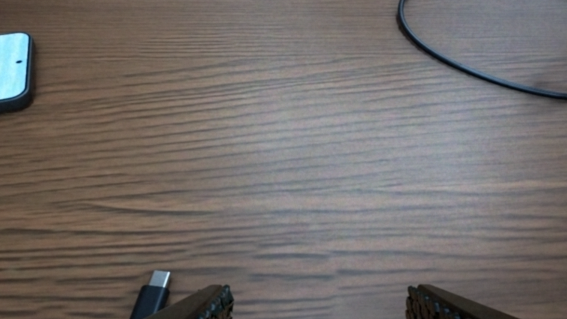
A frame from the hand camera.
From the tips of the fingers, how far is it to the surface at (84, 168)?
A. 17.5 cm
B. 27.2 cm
A. 17.5 cm
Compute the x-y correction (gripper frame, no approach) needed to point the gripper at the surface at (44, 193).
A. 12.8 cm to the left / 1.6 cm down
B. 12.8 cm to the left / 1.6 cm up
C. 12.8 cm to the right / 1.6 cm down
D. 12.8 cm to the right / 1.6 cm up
A. 12.8 cm to the left / 1.6 cm down
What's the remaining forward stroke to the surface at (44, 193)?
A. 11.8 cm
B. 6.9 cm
A. 11.8 cm
